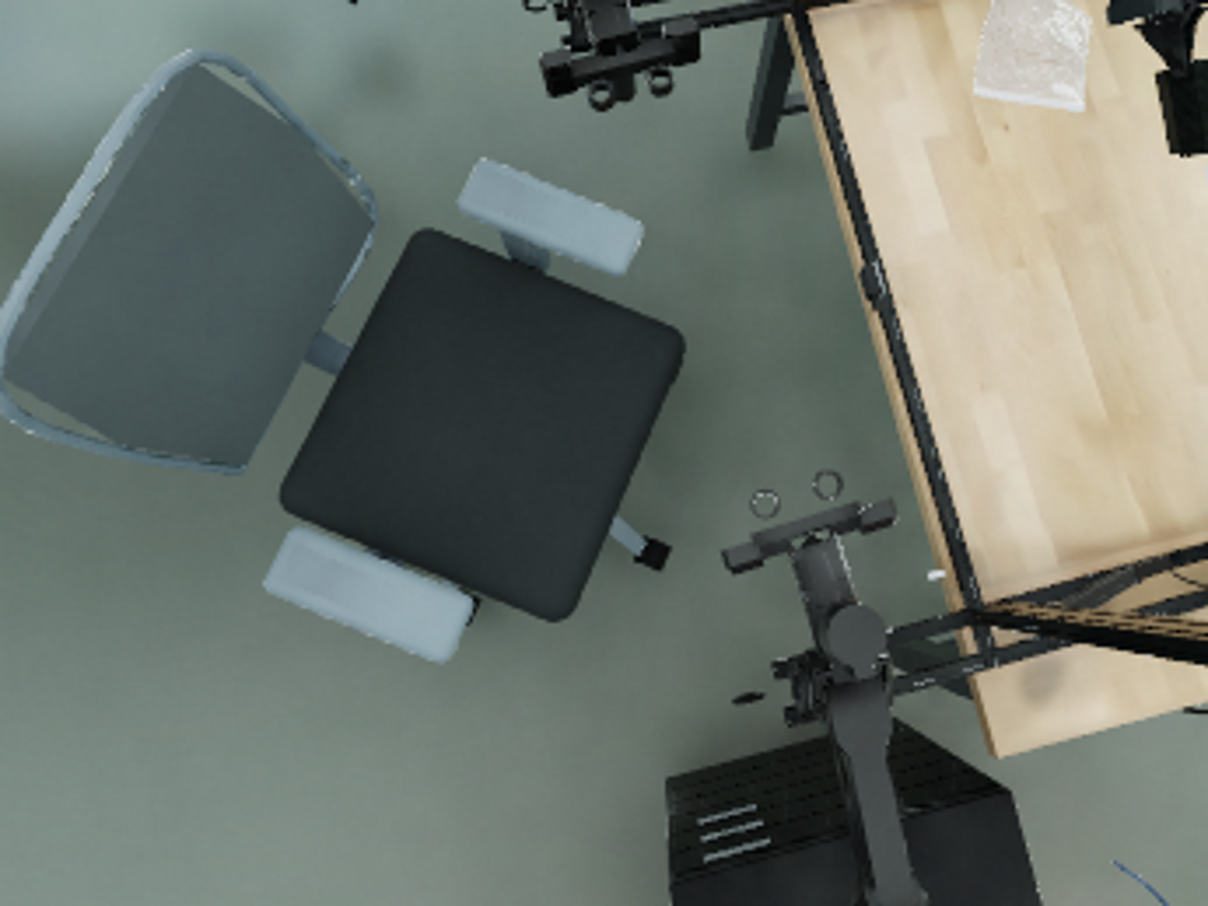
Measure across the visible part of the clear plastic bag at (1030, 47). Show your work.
Real size ≈ 15.1 cm
Edges: (980, 40), (1084, 55)
Size in pixels = √((1084 - 980)² + (55 - 40)²) = 105 px
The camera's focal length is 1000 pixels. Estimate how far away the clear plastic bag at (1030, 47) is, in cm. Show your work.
Depth = focal length × real size / size in pixels = 1000 × 15.1 / 105 = 143.8 cm
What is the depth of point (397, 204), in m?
2.086
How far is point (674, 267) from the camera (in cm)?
210.1
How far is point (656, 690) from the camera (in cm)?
189.5
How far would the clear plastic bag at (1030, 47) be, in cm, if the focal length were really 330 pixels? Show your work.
Depth = focal length × real size / size in pixels = 330 × 15.1 / 105 = 47.5 cm
